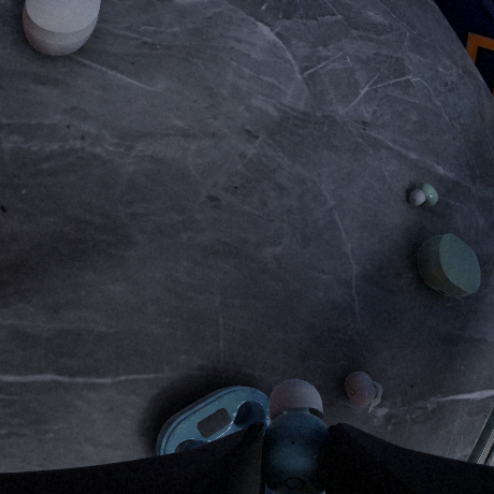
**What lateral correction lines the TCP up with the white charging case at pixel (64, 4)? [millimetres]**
112 left

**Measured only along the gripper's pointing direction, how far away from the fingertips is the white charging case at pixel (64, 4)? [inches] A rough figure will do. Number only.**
3

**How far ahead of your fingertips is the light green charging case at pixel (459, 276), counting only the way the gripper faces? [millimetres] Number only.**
199

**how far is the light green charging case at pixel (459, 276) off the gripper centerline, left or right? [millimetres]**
118 right

